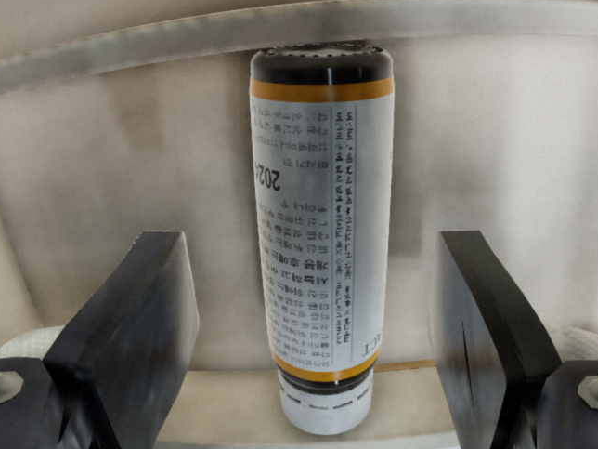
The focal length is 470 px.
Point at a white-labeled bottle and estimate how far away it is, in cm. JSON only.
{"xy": [339, 325], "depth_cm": 8.1}
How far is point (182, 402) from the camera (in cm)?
10.7
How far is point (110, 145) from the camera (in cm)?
9.4
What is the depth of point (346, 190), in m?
0.07
